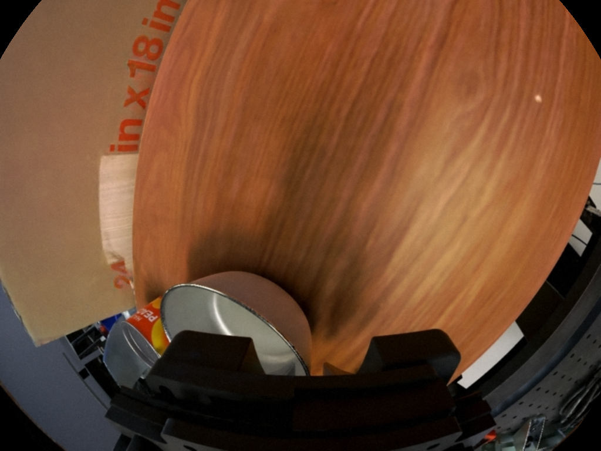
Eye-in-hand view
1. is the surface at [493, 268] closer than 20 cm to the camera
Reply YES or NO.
YES
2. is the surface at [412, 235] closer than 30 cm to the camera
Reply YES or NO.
YES
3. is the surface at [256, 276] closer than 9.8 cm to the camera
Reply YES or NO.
NO
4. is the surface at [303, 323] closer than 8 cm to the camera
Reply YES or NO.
NO
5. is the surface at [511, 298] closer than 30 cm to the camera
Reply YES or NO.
YES
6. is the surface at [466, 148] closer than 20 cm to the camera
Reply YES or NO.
YES
